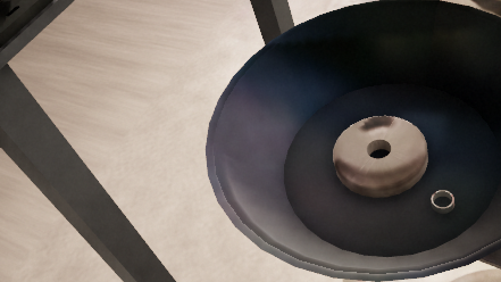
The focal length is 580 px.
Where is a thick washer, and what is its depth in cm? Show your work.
Pixel: (411, 169)
Edges: (333, 156), (428, 156)
Span in the image = 428 - 333 = 95 px
Physical span ~ 5.3 cm
Depth = focal length * physical span / span in the image = 580 * 5.3 / 95 = 32.4 cm
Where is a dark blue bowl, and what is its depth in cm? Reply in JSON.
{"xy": [487, 124], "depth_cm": 33.4}
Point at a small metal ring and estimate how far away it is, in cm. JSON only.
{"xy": [440, 191], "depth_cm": 30.5}
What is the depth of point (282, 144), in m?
0.35
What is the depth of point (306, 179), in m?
0.34
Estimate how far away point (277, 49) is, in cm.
36.2
